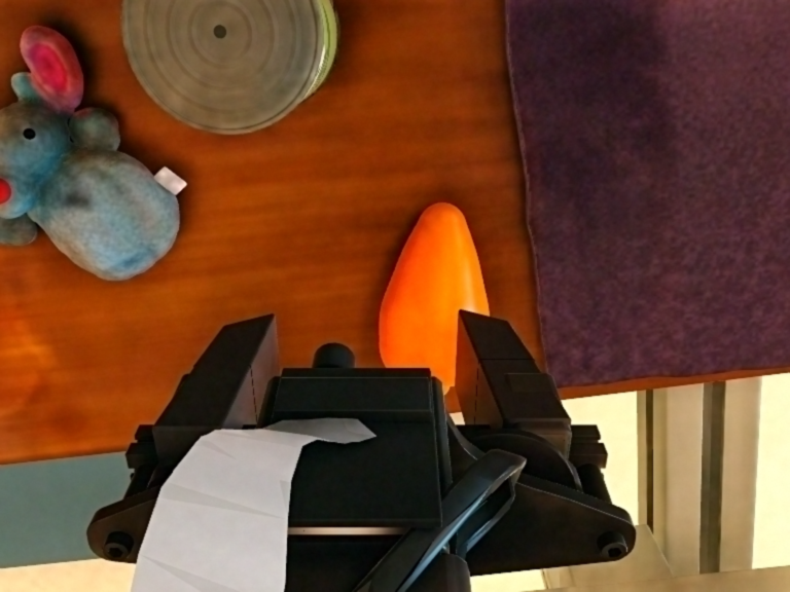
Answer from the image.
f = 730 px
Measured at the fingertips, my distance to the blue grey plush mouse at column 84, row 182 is nine centimetres.
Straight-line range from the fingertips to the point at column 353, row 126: seven centimetres.
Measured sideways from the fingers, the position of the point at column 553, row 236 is six centimetres right.
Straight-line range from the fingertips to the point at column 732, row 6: fourteen centimetres.
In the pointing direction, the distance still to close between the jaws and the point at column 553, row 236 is four centimetres.
